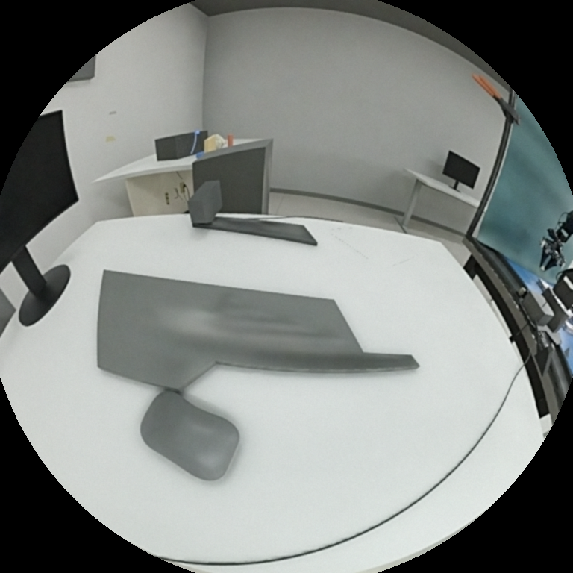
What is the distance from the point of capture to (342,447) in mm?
163

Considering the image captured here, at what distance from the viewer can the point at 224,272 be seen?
0.339 meters

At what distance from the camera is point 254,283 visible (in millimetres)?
326

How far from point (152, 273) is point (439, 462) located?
0.523 metres

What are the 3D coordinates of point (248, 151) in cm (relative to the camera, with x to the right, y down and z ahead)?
(-11.2, -39.5, 50.8)

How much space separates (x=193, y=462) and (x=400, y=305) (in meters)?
0.355

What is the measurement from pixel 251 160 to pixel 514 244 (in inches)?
44.34

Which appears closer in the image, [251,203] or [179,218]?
[179,218]

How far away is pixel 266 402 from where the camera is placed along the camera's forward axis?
197 mm

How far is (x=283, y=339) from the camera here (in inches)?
9.55

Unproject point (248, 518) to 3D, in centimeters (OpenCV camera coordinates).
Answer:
(-3.5, 21.5, 10.2)

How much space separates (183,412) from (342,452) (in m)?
0.161

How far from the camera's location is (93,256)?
0.350 metres

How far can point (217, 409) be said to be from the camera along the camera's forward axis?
0.603 ft

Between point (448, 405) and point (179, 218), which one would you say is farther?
point (179, 218)

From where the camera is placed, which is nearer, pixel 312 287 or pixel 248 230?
pixel 312 287

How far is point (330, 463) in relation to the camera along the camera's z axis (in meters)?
0.150
